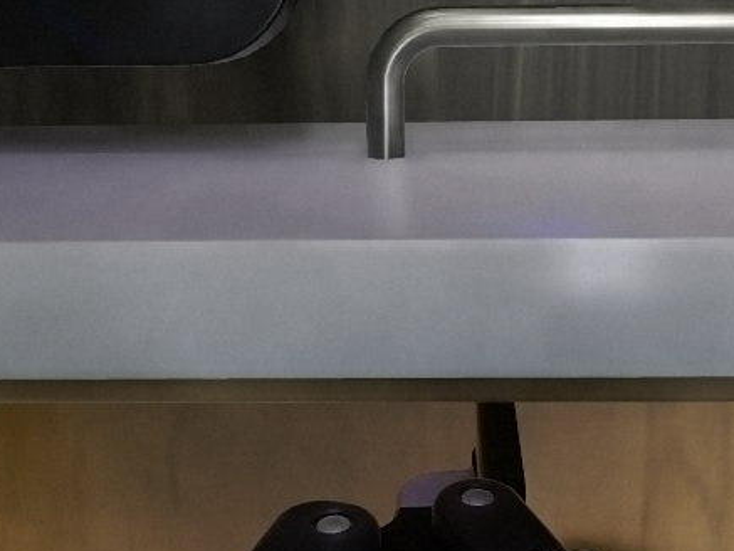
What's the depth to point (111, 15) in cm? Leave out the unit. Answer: 17.4
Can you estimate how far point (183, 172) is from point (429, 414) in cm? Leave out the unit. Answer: 9.4
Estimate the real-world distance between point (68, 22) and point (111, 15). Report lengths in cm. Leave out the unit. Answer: 0.9
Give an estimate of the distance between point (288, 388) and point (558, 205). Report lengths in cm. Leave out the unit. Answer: 5.1
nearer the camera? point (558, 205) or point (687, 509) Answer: point (558, 205)
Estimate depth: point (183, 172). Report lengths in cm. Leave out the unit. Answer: 17.2
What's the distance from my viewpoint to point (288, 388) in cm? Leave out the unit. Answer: 14.1
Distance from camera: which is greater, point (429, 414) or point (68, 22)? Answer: point (429, 414)
